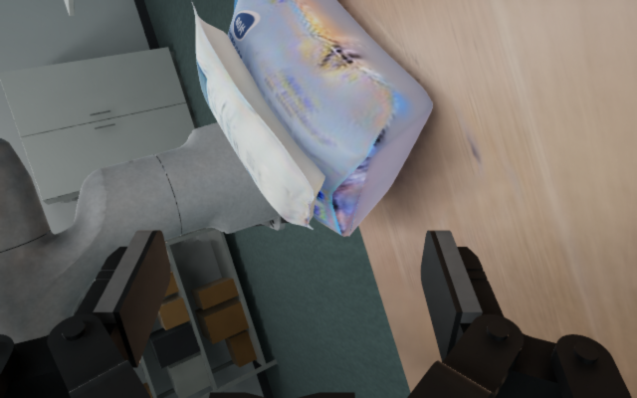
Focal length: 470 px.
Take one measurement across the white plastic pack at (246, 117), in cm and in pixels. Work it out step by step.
True span ≈ 16.0 cm
Endpoints: (196, 44), (313, 213)
Span in pixels = √((313 − 196)² + (213 − 44)²) = 206 px
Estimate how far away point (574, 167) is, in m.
0.272
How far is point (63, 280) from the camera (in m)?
0.516
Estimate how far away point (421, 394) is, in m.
0.092
